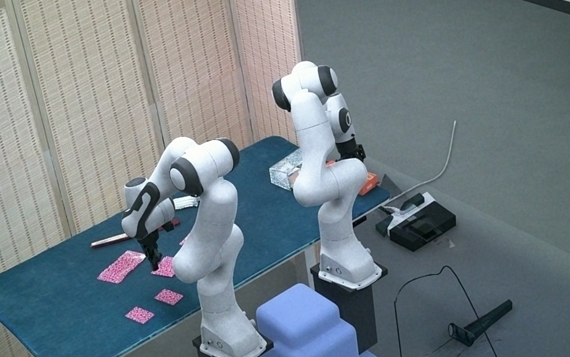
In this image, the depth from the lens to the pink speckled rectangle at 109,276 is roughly 4.03 m.
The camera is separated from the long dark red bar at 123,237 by 4.21 m.
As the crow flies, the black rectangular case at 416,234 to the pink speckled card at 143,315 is 1.87 m.
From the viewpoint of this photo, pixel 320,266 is 3.86 m away.
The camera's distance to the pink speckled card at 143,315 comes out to 3.82 m.
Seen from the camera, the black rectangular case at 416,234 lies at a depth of 5.33 m.
